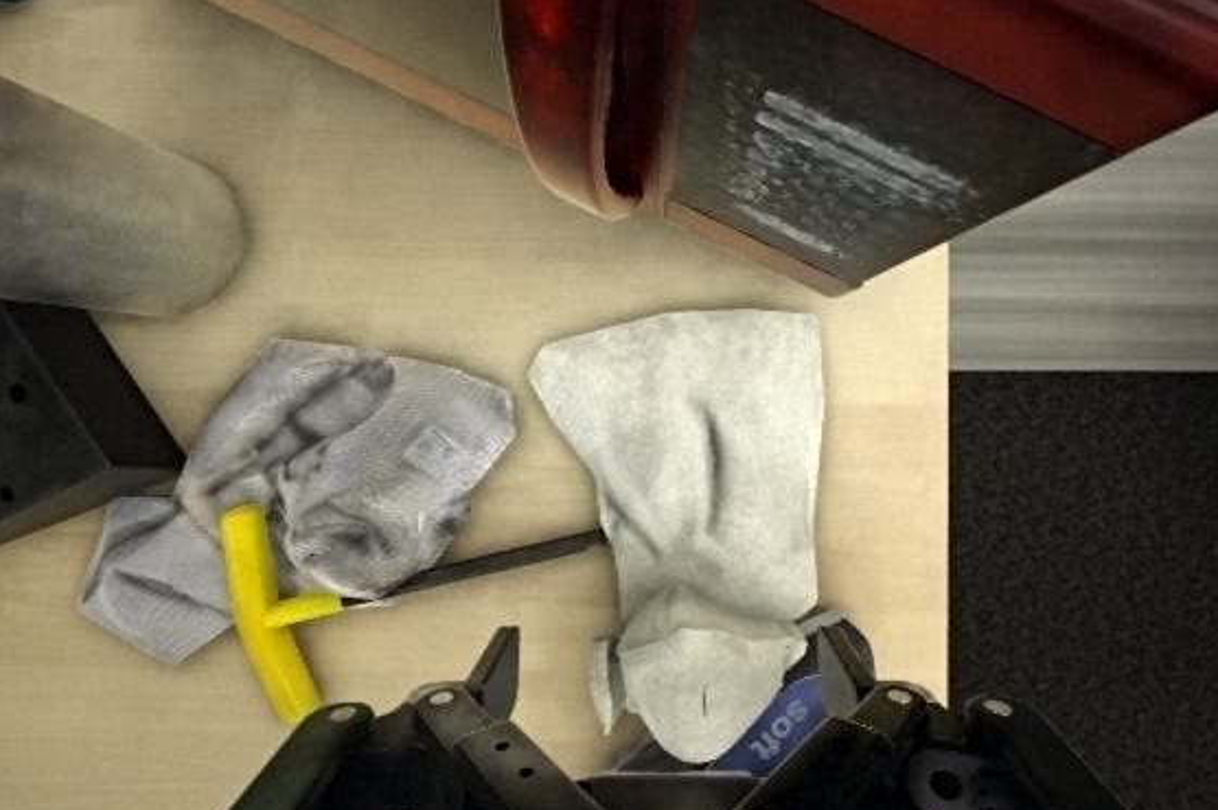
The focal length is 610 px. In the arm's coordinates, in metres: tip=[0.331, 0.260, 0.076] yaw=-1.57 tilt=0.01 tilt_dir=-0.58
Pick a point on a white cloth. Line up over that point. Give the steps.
White cloth: at (721, 607)
Where the gripper would land: (664, 521)
Gap right in the image ≈ 0.033 m
Gap up in the image ≈ -0.049 m
Image right, in the arm's axes = (cos(yaw), sin(yaw)) = (cos(-1.57), sin(-1.57)) = (0.001, -1.000)
Image up, in the arm's axes = (-sin(yaw), cos(yaw)) = (1.000, 0.001)
Move = gap right × image right + gap up × image up = 0.033 × (0.001, -1.000) + (-0.049) × (1.000, 0.001) = (-0.049, -0.033) m
New position = tip + move = (0.331, 0.260) + (-0.049, -0.033) = (0.282, 0.227) m
Length of the move = √((-0.049)² + (-0.033)²) = 0.059 m
Lined up to begin with (within 0.02 m)? 0.059 ≥ 0.02, so no
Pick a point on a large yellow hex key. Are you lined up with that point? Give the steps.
Large yellow hex key: at (261, 620)
Where the gripper would land: (664, 521)
Gap right in the image ≈ -0.230 m
Gap up in the image ≈ -0.059 m
Image right, in the arm's axes = (cos(yaw), sin(yaw)) = (cos(-1.57), sin(-1.57)) = (0.001, -1.000)
Image up, in the arm's axes = (-sin(yaw), cos(yaw)) = (1.000, 0.001)
Move = gap right × image right + gap up × image up = -0.230 × (0.001, -1.000) + (-0.059) × (1.000, 0.001) = (-0.059, 0.230) m
New position = tip + move = (0.331, 0.260) + (-0.059, 0.230) = (0.272, 0.490) m
Length of the move = √((-0.059)² + 0.230²) = 0.237 m
Lined up (within 0.02 m)? 0.237 ≥ 0.02, so no
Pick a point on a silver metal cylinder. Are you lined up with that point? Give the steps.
Silver metal cylinder: at (97, 189)
Where the gripper would land: (664, 521)
Gap right in the image ≈ -0.264 m
Gap up in the image ≈ 0.167 m
Image right, in the arm's axes = (cos(yaw), sin(yaw)) = (cos(-1.57), sin(-1.57)) = (0.001, -1.000)
Image up, in the arm's axes = (-sin(yaw), cos(yaw)) = (1.000, 0.001)
Move = gap right × image right + gap up × image up = -0.264 × (0.001, -1.000) + 0.167 × (1.000, 0.001) = (0.167, 0.264) m
New position = tip + move = (0.331, 0.260) + (0.167, 0.264) = (0.498, 0.524) m
Length of the move = √(0.167² + 0.264²) = 0.312 m
Lined up (within 0.02 m)? 0.312 ≥ 0.02, so no
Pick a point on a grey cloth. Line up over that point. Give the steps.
Grey cloth: at (393, 447)
Where the gripper would land: (664, 521)
Gap right in the image ≈ -0.150 m
Gap up in the image ≈ 0.041 m
Image right, in the arm's axes = (cos(yaw), sin(yaw)) = (cos(-1.57), sin(-1.57)) = (0.001, -1.000)
Image up, in the arm's axes = (-sin(yaw), cos(yaw)) = (1.000, 0.001)
Move = gap right × image right + gap up × image up = -0.150 × (0.001, -1.000) + 0.041 × (1.000, 0.001) = (0.041, 0.150) m
New position = tip + move = (0.331, 0.260) + (0.041, 0.150) = (0.372, 0.410) m
Length of the move = √(0.041² + 0.150²) = 0.156 m
Lined up to begin with (within 0.02 m)? 0.156 ≥ 0.02, so no
